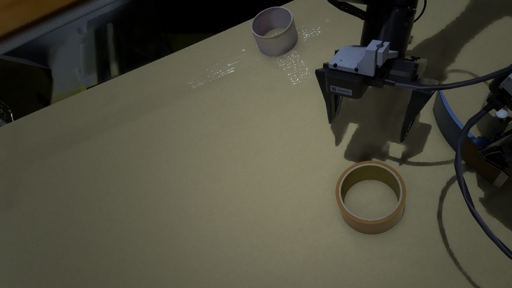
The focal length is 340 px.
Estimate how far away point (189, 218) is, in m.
0.544
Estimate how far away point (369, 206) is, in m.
0.485
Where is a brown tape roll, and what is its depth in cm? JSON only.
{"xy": [397, 184], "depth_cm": 44.9}
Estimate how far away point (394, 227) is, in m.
0.464
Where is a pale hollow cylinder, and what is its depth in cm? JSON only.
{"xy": [271, 19], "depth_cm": 67.5}
